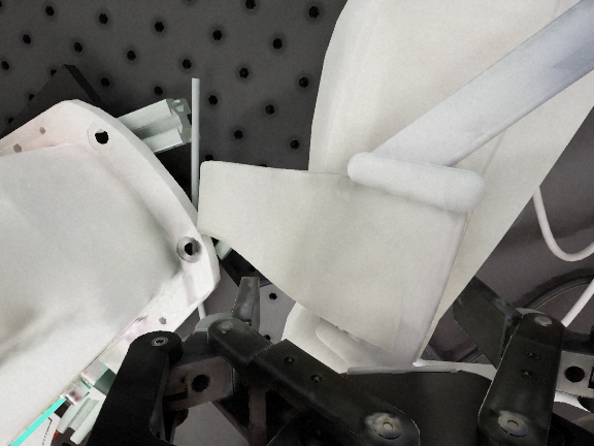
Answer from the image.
camera-to-pixel [17, 179] distance: 168mm
Cam-frame TCP up/down to face pixel [135, 30]: Up
pixel [135, 30] side-to-side offset relative to the gripper: Left: 118mm
fingertip distance (pixel [523, 262]): 134mm
TCP correction for pixel [17, 179]: Left: 153mm and up: 49mm
end effector advance needed to reach pixel [135, 30]: 88mm
